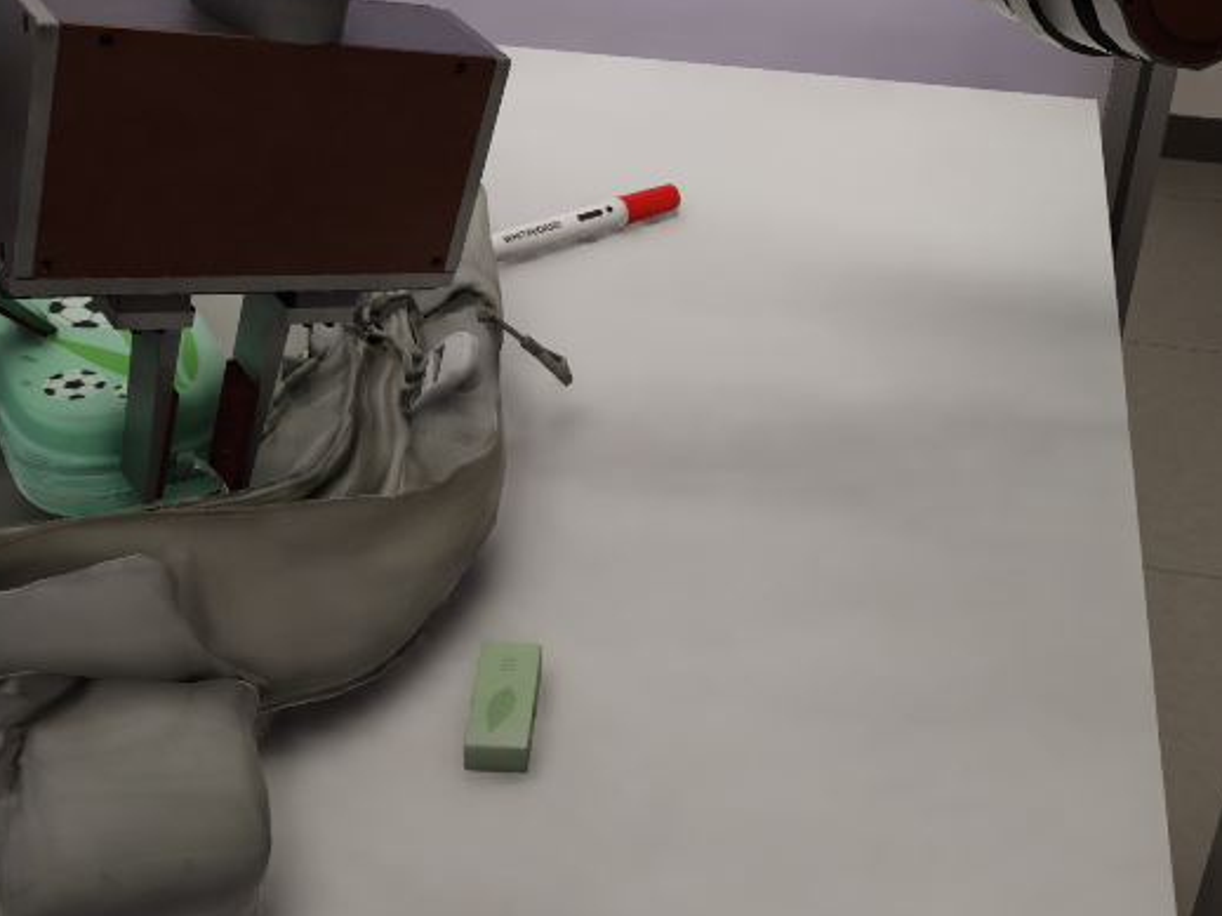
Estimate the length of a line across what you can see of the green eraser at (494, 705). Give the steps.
Actual size ≈ 2.2 cm
Endpoints: (470, 702), (536, 711)
Size in the image = √((536 - 470)² + (711 - 702)²) = 67 px
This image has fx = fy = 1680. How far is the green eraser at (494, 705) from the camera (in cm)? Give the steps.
Distance = focal length · actual size / size in the image = 1680 · 2.2 / 67 = 55.2 cm
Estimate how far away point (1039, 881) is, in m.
0.50
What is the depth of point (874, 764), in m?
0.55
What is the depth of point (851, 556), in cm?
64.5
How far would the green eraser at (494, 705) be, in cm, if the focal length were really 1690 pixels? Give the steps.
Distance = focal length · actual size / size in the image = 1690 · 2.2 / 67 = 55.5 cm
